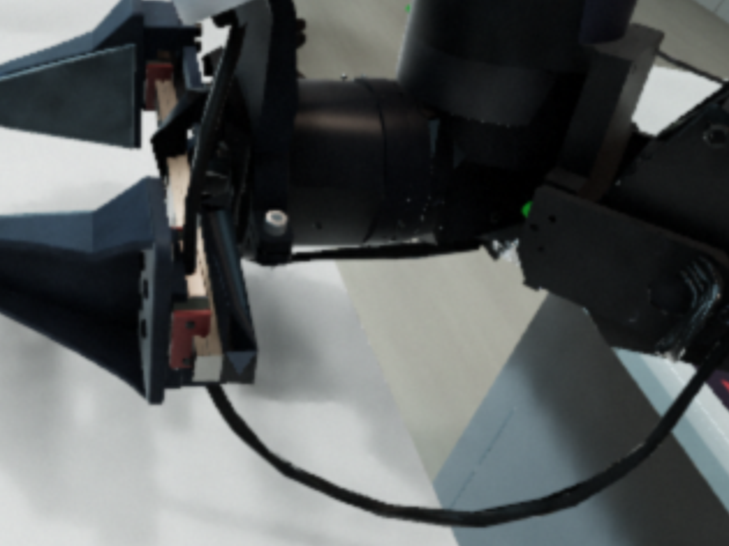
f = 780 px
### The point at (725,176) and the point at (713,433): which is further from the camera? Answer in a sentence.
It would be the point at (713,433).

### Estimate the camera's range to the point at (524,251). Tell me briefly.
About 25.4cm from the camera.

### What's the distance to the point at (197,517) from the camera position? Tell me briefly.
Approximately 25.3cm.

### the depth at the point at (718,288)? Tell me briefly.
Somewhere near 22.4cm.

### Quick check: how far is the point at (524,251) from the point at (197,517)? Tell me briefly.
Just about 13.0cm.

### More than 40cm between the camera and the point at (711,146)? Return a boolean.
False

